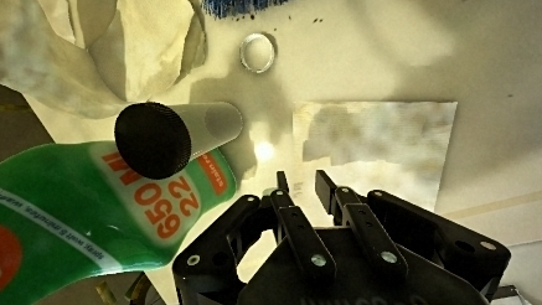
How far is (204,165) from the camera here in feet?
0.643

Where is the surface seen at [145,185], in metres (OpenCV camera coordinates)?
(-0.092, 0.024, 0.138)

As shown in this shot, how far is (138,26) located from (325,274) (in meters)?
0.288

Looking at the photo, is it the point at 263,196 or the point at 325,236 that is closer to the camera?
the point at 325,236

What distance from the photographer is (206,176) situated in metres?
0.193

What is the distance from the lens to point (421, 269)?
0.071 metres

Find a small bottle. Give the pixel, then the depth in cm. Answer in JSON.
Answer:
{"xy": [226, 127], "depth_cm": 17.4}

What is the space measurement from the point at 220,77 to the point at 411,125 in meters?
0.196

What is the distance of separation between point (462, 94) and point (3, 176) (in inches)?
12.11

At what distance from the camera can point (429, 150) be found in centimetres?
17.5

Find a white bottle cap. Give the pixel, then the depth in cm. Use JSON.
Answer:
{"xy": [256, 57], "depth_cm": 18.9}

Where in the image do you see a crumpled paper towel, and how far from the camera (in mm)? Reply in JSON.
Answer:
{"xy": [149, 44], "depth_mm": 213}

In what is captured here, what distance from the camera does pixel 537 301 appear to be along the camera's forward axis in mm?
272

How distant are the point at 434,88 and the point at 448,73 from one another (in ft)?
0.046

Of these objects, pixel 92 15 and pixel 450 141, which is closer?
pixel 450 141

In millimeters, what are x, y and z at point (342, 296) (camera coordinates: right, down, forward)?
(23, 47, 61)

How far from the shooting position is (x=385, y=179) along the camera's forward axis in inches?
7.47

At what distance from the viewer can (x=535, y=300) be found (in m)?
0.273

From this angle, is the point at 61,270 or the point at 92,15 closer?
the point at 61,270

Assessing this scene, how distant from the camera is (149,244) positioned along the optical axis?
4.97 inches
